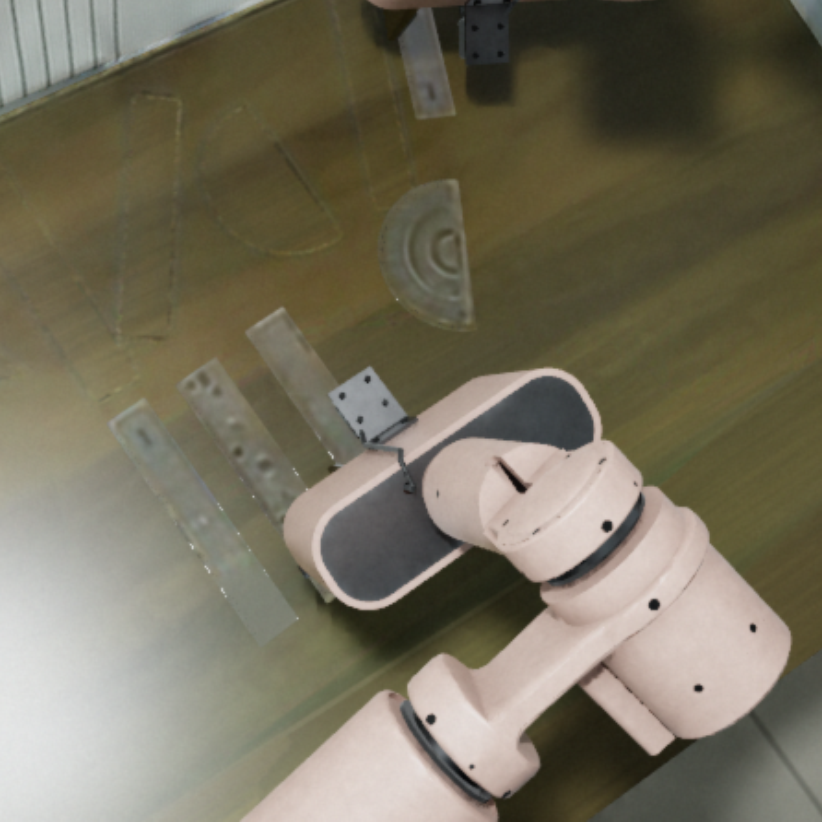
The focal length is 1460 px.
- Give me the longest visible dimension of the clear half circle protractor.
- 9 cm
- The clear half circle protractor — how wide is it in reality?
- 6 cm
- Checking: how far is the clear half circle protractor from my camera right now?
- 94 cm
